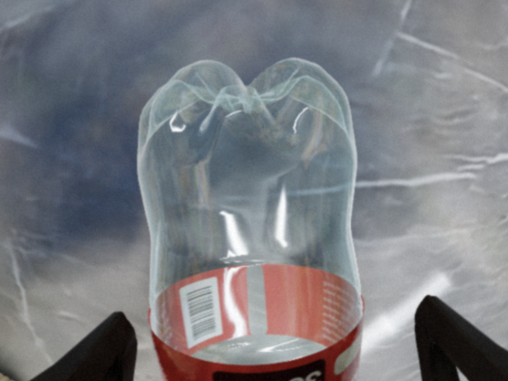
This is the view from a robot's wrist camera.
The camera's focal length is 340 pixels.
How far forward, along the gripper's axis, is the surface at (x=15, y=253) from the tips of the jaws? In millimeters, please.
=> About 28 mm
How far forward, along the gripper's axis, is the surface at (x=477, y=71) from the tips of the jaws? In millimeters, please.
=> About 61 mm
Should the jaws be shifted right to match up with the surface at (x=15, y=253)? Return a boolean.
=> False
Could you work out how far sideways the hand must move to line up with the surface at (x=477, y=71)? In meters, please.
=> 0.088 m right
